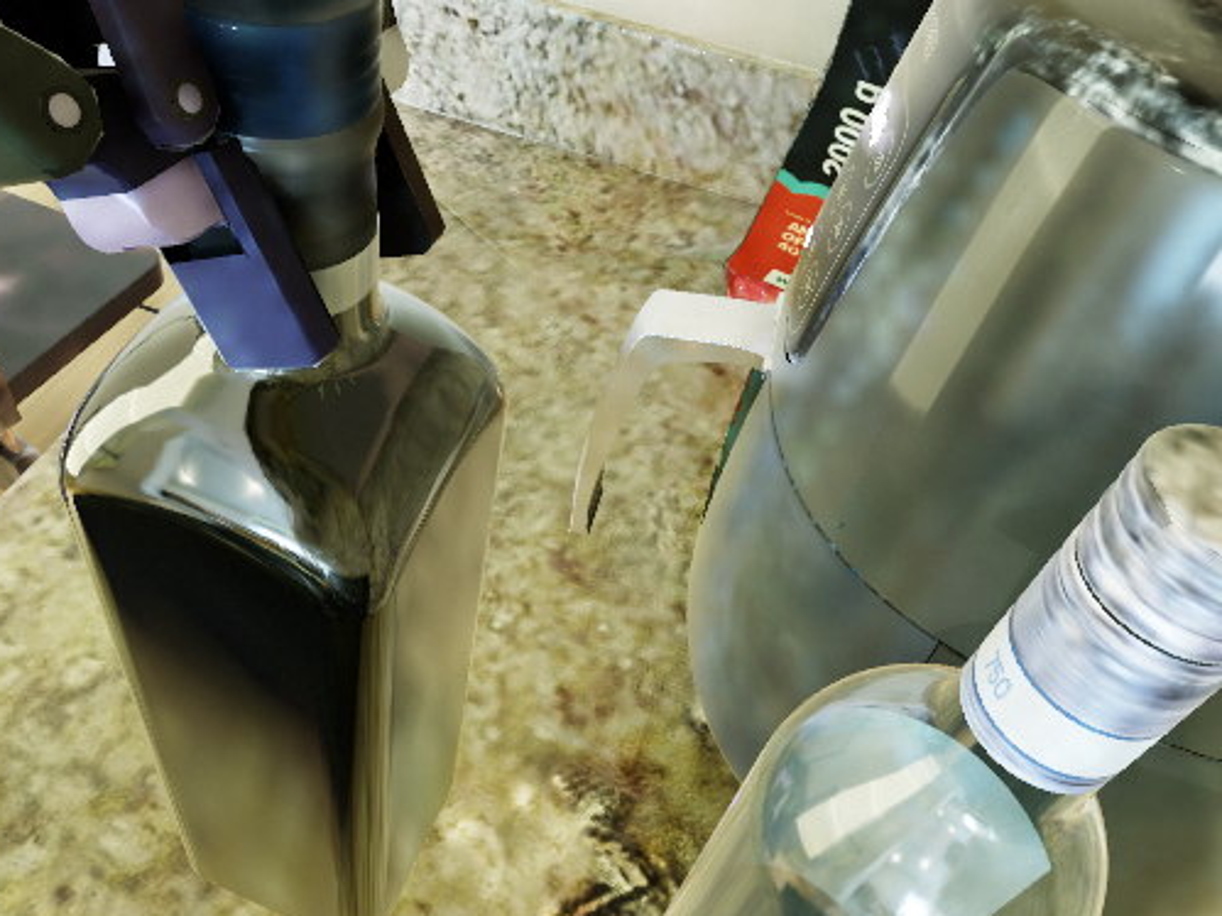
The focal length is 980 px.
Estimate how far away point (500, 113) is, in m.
0.76
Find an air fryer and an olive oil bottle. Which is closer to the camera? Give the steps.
Air fryer: at (760, 655), depth ≈ 34.5 cm
Olive oil bottle: at (270, 689), depth ≈ 21.3 cm
Compare the depths: 21.3 < 34.5
Answer: olive oil bottle
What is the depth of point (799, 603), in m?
0.32
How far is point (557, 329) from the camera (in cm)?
61.5
